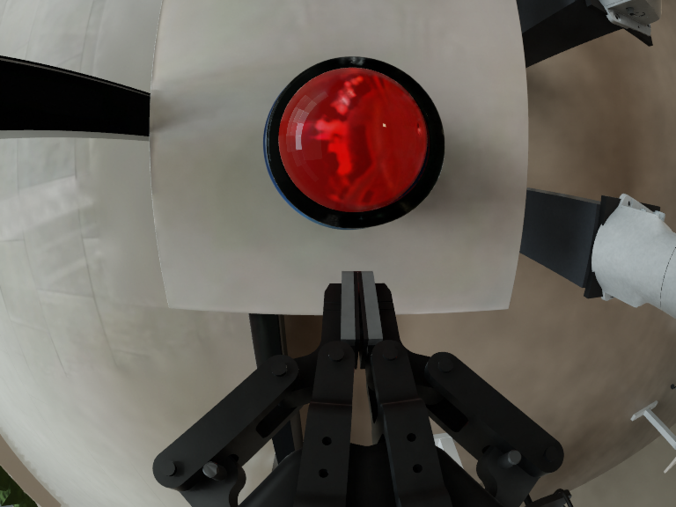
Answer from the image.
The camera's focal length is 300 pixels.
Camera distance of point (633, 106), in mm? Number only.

828

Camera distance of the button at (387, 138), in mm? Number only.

132

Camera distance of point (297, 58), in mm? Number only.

224

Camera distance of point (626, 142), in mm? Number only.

887

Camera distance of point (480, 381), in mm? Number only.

82

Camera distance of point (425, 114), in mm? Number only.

143

